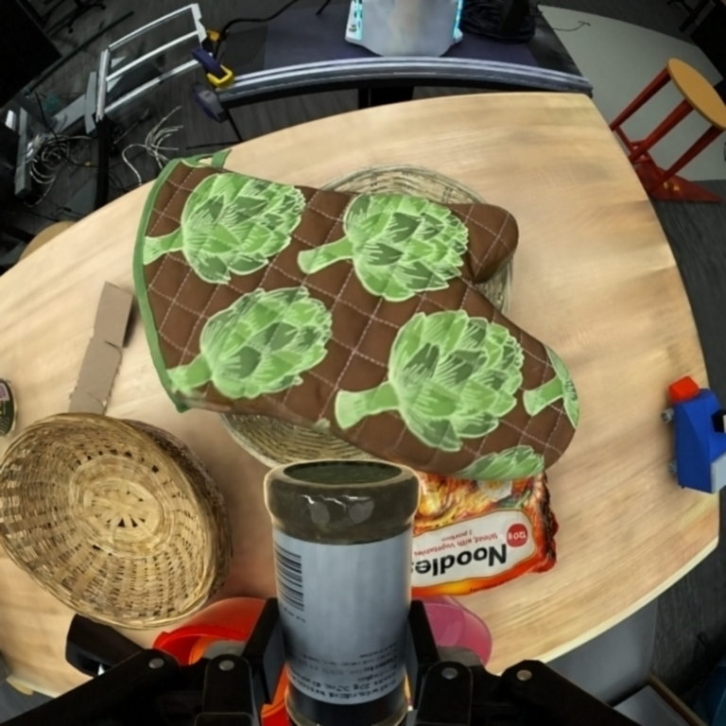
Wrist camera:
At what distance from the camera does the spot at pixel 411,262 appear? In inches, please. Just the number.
7.8
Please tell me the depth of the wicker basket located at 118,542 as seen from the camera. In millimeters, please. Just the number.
243
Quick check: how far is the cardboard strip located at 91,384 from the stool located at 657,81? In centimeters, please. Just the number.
192.1
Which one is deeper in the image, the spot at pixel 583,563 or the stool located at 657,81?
stool located at 657,81
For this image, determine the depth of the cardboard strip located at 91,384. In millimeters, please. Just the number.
272
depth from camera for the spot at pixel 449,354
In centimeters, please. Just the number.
19.4
